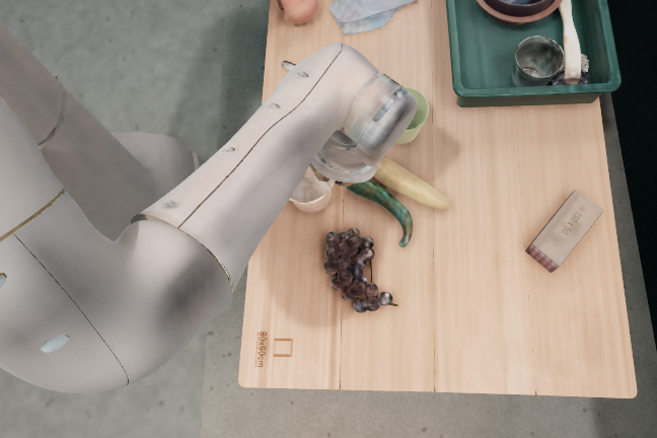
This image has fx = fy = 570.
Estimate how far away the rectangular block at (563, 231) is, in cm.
90.8
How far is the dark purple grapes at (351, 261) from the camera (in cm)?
90.5
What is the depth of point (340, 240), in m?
0.894
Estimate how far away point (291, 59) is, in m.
1.040
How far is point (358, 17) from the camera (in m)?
1.048
